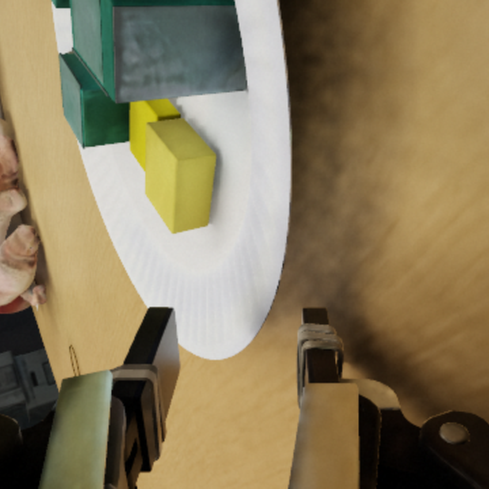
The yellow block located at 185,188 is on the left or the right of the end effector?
Left.
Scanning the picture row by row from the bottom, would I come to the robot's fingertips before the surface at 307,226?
Yes.
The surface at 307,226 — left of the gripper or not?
No.
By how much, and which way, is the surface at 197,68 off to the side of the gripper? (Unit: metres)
0.012 m left.
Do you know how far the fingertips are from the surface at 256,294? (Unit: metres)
0.012 m.
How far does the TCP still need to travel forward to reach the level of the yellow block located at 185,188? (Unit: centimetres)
5.2 cm.
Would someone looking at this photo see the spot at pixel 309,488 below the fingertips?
Yes.
